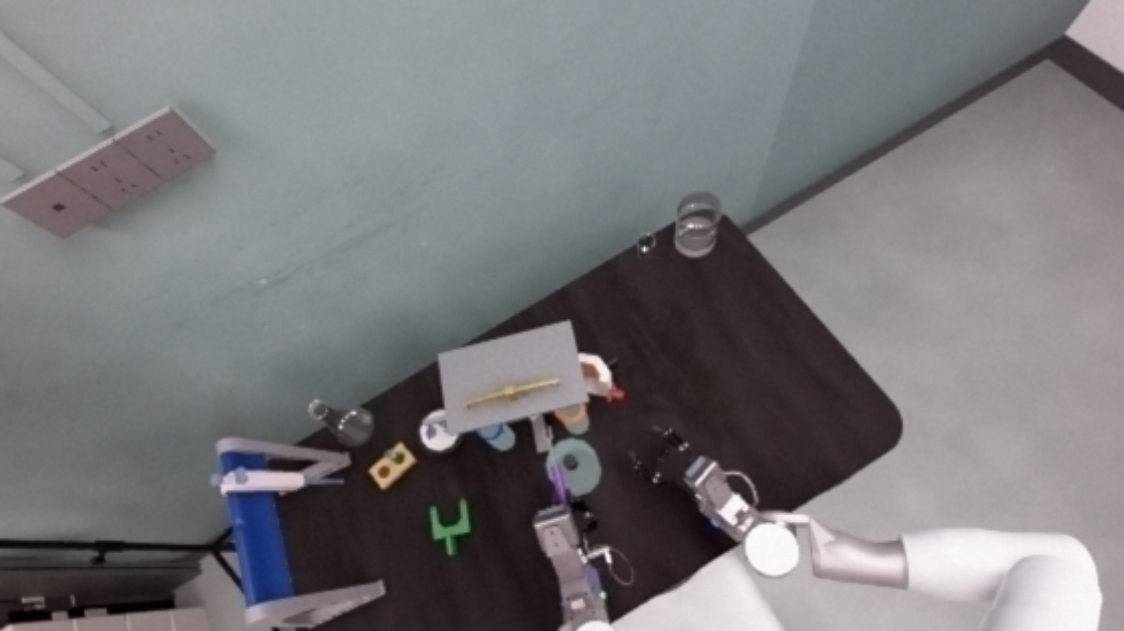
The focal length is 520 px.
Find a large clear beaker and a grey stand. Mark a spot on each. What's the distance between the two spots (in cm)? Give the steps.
Large clear beaker: at (702, 226), depth ~ 105.4 cm
Grey stand: at (481, 374), depth ~ 85.2 cm
Gap in the image plane ~ 52.2 cm
Depth gap = 105.4 - 85.2 = 20.2 cm
Total distance = sqrt(gap in the image plane**2 + depth gap**2) = sqrt(52.2**2 + 20.2**2) = 56.0 cm
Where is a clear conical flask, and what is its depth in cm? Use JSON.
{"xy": [360, 427], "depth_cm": 105.6}
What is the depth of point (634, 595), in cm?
91.6
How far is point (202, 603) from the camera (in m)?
1.81
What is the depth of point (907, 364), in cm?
171.1
